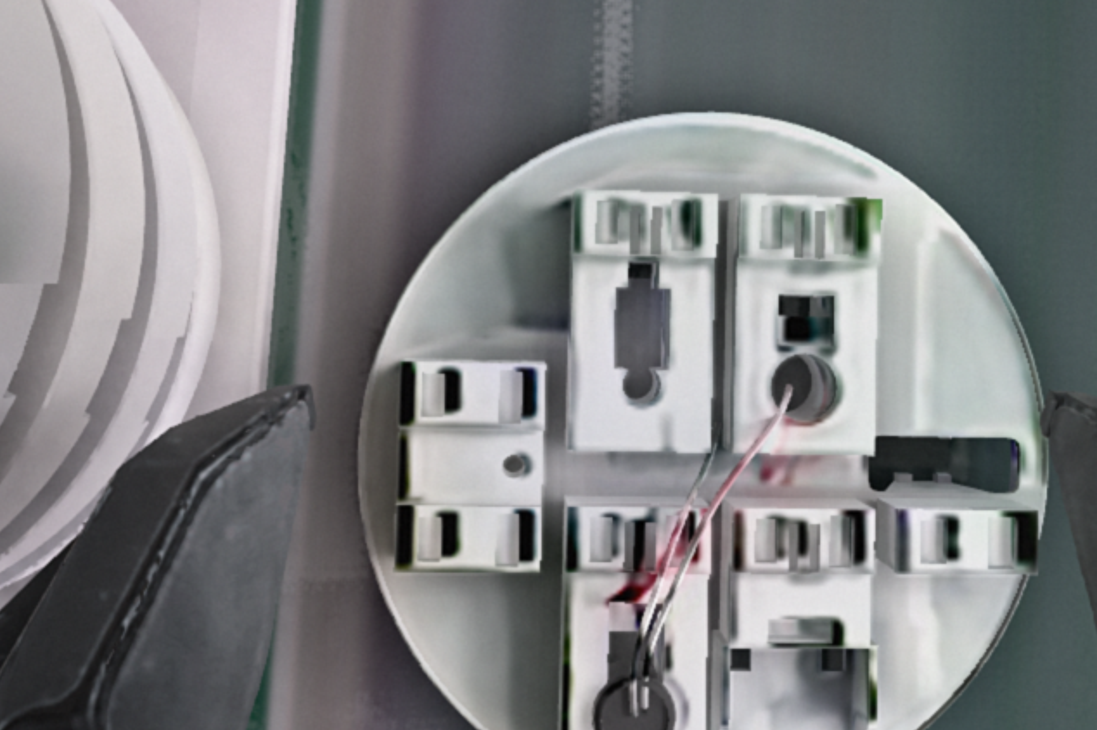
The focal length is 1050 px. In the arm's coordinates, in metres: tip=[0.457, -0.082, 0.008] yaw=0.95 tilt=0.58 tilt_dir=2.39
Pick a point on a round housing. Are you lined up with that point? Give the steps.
Round housing: at (732, 504)
Where the gripper would land: (635, 380)
Error right in the image: about 0.014 m
Error up in the image: about -0.017 m
Image right, in the arm's axes = (cos(yaw), sin(yaw)) = (cos(0.95), sin(0.95)) = (0.582, 0.813)
Image up, in the arm's axes = (-sin(yaw), cos(yaw)) = (-0.813, 0.582)
Move = error right * image right + error up * image up = 0.014 * (0.582, 0.813) + (-0.017) * (-0.813, 0.582) = (0.022, 0.001) m
New position = tip + move = (0.457, -0.082) + (0.022, 0.001) = (0.479, -0.081) m
Distance to move = sqrt(0.022^2 + 0.001^2) = 0.022 m
Lined up (within 0.02 m)? 0.022 >= 0.02, so no
